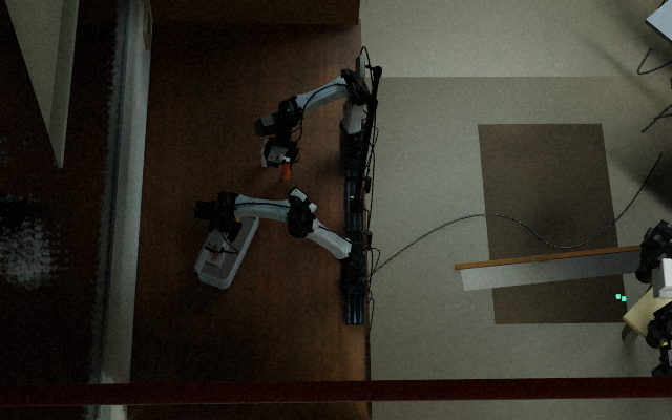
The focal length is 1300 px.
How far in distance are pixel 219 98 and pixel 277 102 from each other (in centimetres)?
21.7

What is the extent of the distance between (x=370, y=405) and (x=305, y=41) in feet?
4.868

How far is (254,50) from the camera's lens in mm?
4977

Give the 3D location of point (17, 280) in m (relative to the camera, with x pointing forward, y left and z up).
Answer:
(2.760, 0.677, -0.151)

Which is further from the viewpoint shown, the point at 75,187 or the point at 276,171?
the point at 276,171

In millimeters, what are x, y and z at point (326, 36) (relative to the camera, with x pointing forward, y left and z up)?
(5019, 39, 671)

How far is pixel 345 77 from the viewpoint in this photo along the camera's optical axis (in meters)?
4.397

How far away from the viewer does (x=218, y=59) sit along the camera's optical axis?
4.954 m

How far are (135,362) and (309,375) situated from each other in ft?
1.921

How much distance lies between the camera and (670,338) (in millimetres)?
4248

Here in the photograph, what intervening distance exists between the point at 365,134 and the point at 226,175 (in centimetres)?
73.0

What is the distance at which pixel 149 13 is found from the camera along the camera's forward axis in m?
4.777

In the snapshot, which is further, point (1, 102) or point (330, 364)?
point (330, 364)

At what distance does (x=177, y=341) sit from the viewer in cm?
441.8

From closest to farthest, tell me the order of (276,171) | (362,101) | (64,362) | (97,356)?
(64,362)
(97,356)
(362,101)
(276,171)

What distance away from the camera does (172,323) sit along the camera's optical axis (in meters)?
4.448

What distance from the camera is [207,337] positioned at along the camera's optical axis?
4.429m

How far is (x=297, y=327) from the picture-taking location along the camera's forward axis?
14.621ft

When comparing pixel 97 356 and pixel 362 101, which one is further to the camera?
pixel 362 101

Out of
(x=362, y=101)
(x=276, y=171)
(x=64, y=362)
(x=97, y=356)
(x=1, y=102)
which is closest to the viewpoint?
(x=1, y=102)

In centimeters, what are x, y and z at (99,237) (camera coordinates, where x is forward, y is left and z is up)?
(391.8, 71.4, -8.4)

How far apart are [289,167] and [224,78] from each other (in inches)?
23.07

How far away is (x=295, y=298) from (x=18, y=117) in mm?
1890
